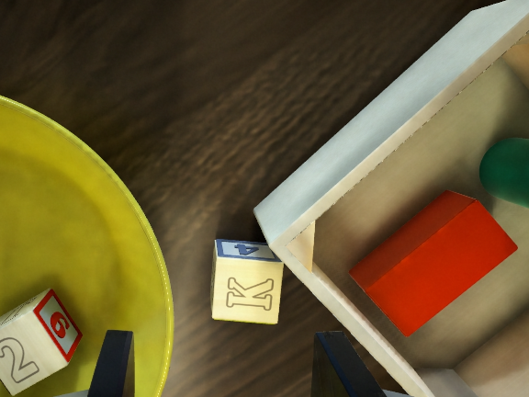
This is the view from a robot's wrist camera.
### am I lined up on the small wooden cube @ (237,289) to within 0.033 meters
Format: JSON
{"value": true}

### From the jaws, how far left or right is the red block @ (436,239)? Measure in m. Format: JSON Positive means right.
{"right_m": 0.094}

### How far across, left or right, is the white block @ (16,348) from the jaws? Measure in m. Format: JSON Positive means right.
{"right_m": -0.085}

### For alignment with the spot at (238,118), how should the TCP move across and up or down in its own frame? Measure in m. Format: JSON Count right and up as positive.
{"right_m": 0.014, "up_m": 0.058}

